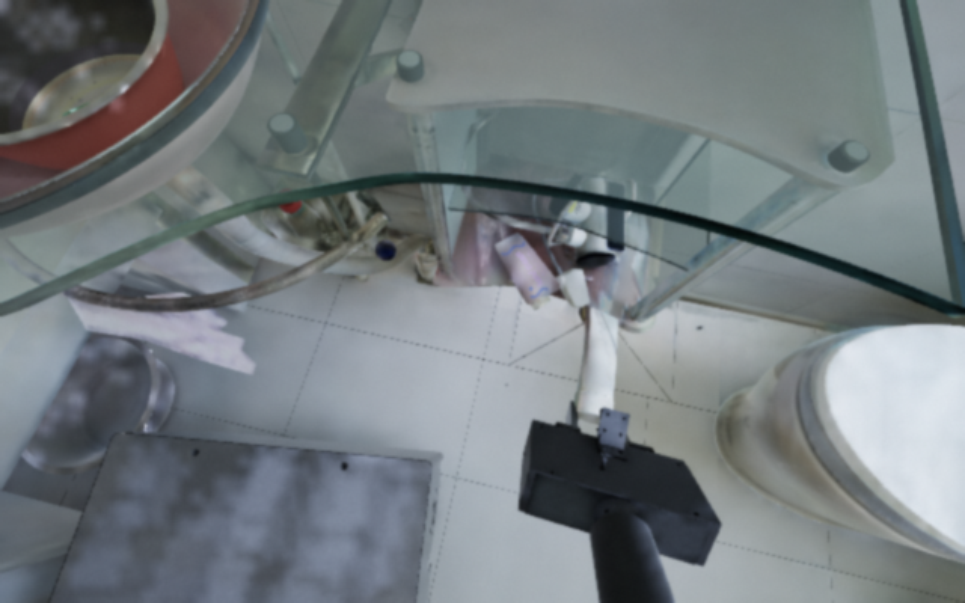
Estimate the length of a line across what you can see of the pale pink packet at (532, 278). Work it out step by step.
True span ≈ 13.5 cm
Opposite edges: (505, 238), (548, 302)
Span in pixels = √((548 - 505)² + (302 - 238)²) = 77 px
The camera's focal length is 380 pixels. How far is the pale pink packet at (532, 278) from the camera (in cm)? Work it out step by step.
Distance from the camera = focal length · true span / span in pixels = 380 · 13.5 / 77 = 66.6 cm
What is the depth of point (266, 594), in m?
0.570
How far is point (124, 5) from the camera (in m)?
0.373
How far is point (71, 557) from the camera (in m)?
0.579
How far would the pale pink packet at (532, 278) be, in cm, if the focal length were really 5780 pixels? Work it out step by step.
Distance from the camera = focal length · true span / span in pixels = 5780 · 13.5 / 77 = 1013.4 cm
